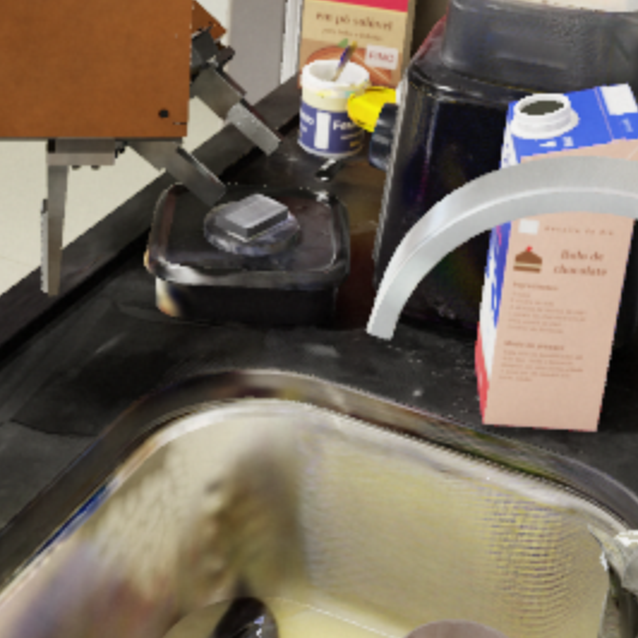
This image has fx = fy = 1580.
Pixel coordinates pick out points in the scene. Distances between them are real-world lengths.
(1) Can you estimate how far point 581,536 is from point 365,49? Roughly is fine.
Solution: 51 cm
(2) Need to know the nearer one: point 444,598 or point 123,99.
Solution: point 123,99
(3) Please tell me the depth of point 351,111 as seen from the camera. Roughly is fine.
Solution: 118 cm
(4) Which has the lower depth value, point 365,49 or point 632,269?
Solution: point 632,269
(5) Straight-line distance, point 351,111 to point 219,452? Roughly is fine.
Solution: 32 cm
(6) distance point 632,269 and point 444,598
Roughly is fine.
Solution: 23 cm
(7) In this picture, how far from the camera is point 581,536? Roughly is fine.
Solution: 92 cm
